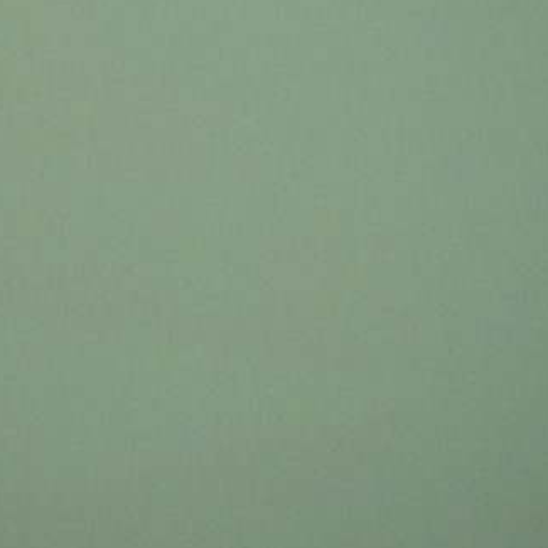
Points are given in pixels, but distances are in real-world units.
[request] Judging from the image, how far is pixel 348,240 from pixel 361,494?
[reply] Best guess: 2.5 cm.
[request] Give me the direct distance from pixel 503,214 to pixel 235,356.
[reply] About 2.7 cm apart.
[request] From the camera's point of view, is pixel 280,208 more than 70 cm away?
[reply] No
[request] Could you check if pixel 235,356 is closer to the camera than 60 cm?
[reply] Yes
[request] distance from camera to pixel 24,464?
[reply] Maybe 33.3 cm.
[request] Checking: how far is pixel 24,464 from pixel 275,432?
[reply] Estimated: 2.0 cm.
